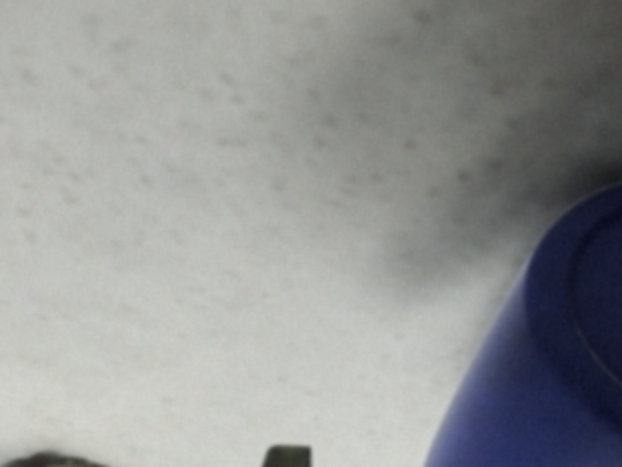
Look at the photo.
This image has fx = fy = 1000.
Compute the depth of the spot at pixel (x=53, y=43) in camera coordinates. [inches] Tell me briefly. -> Roughly 5.3 inches from the viewpoint.
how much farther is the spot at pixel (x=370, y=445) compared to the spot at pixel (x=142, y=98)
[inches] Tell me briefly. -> Something like 4.3 inches.
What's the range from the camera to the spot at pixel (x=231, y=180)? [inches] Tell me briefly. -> Somewhere near 6.2 inches.
